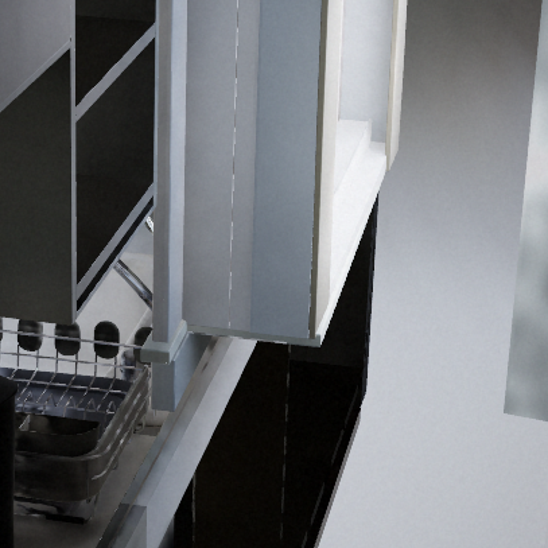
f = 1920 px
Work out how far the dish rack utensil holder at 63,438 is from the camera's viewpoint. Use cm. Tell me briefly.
Looks like 251 centimeters.
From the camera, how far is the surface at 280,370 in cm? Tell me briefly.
Its depth is about 362 centimeters.
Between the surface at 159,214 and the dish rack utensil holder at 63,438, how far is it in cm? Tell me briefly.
About 32 centimeters apart.
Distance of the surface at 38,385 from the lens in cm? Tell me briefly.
Roughly 291 centimeters.
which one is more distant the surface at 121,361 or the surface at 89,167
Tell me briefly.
The surface at 121,361, by depth.
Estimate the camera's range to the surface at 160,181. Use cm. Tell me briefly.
Looks like 243 centimeters.
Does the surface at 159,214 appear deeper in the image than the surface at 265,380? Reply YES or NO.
NO
